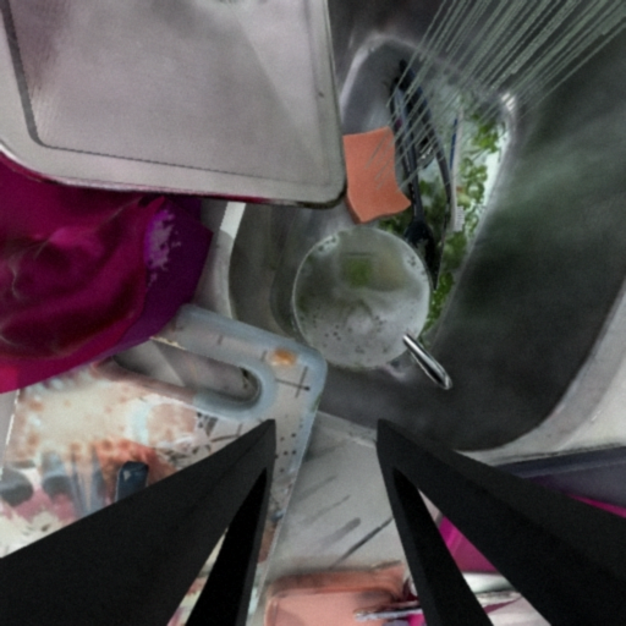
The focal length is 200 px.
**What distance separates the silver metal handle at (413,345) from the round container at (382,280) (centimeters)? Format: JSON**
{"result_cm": 9.0}

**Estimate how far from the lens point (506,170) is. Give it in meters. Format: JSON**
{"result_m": 0.297}

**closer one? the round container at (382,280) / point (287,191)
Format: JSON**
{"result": "point (287,191)"}

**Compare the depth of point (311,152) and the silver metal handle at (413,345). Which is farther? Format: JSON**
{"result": "silver metal handle at (413,345)"}

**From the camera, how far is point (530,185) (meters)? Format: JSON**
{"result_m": 0.260}

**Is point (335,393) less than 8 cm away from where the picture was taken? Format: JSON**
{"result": false}

